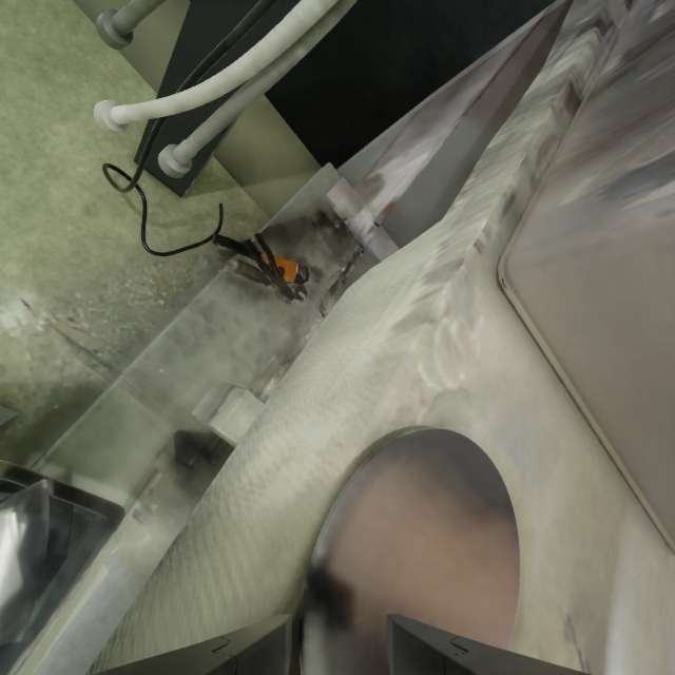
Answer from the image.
The spot at pixel x=589, y=265 vs the spot at pixel x=180, y=193: is the first one nearer the camera? Answer yes or no.
yes
The spot at pixel x=345, y=10 or the spot at pixel x=209, y=134, which one's closer?
the spot at pixel x=345, y=10
From the camera, how far is the spot at pixel x=590, y=138? I need it in cm.
24 centimetres
Of the spot at pixel x=368, y=598 and the spot at pixel x=584, y=193, which lies nearer to the camera?
the spot at pixel x=368, y=598
What is the true 3D distance from the spot at pixel x=590, y=138 to the spot at pixel x=345, y=10? I need it in cm.
16 centimetres
